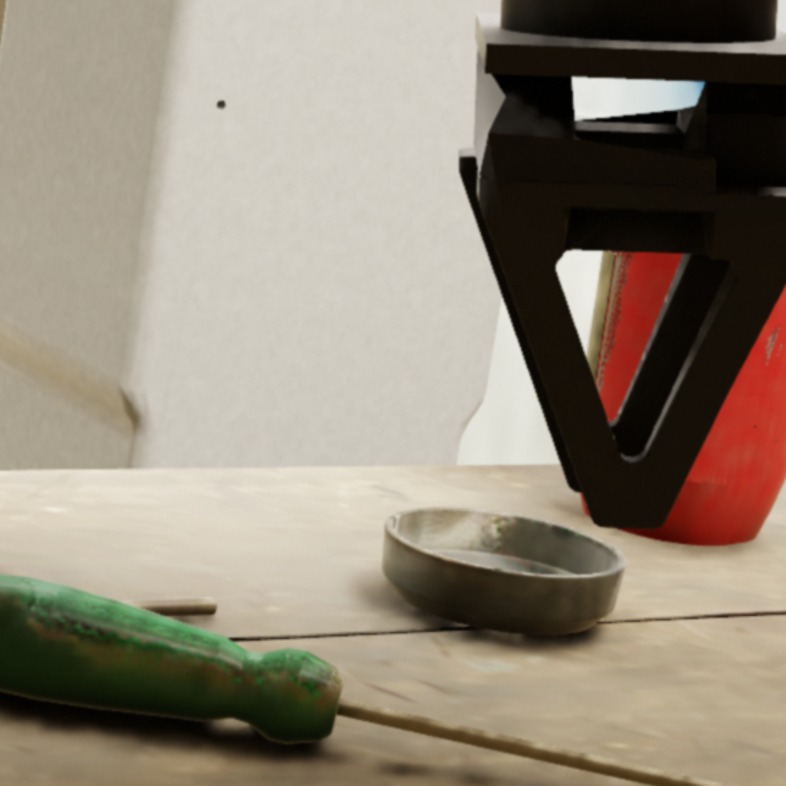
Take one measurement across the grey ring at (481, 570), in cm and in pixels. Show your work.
Actual span ≈ 6.1 cm
Edges: (383, 552), (618, 591)
Span in pixels = √((618 − 383)² + (591 − 552)²) = 238 px
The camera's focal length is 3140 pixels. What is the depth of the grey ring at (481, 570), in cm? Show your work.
Distance = focal length × actual span / span in pixels = 3140 × 6.1 / 238 = 80.5 cm
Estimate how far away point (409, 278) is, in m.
1.335
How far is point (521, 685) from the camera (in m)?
0.749
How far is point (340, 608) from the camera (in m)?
0.792
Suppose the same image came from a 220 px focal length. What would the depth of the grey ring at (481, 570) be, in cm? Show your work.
Distance = focal length × actual span / span in pixels = 220 × 6.1 / 238 = 5.6 cm
